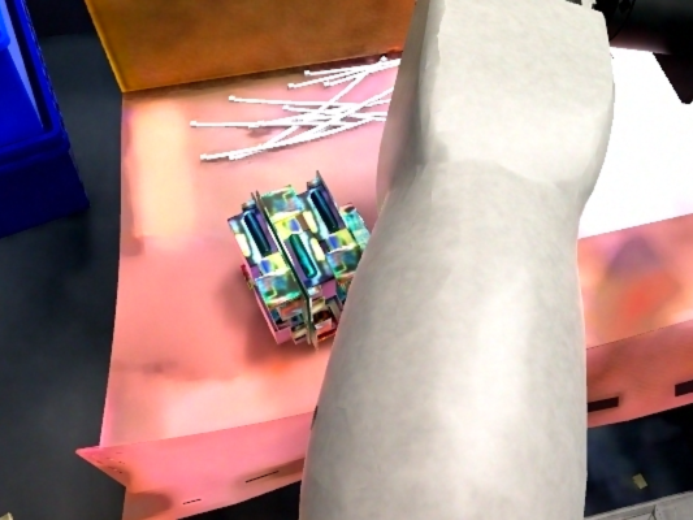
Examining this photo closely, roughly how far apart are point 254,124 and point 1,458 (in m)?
0.941

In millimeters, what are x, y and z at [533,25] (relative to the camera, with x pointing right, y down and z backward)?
(87, -109, -316)

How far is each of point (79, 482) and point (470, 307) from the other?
3.793 ft

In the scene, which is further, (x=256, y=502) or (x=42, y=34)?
(x=42, y=34)

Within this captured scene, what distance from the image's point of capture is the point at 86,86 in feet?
5.262

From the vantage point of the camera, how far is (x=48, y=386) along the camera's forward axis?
127.9 cm

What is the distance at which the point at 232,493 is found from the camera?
51.5cm

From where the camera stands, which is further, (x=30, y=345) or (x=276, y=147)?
(x=30, y=345)

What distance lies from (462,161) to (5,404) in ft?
4.059

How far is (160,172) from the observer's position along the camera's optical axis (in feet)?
1.952

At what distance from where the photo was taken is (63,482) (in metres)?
1.202

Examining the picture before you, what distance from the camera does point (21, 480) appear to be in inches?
47.34

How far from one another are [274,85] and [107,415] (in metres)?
0.329

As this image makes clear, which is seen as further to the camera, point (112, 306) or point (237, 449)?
point (112, 306)

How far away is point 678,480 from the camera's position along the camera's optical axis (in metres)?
1.224

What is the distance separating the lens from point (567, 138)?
28.8 centimetres

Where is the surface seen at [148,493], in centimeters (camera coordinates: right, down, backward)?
(-14.7, 17.4, -50.4)

